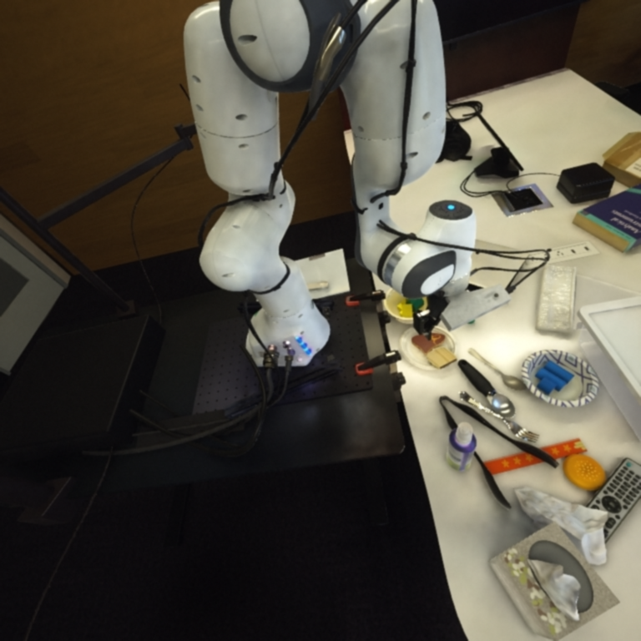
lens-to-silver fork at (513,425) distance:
77.0 cm
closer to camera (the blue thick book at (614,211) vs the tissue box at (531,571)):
The tissue box
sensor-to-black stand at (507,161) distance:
131.4 cm
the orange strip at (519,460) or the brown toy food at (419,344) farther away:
The brown toy food
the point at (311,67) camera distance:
28.8 cm
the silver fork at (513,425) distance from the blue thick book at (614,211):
79.6 cm
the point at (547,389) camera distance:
77.9 cm
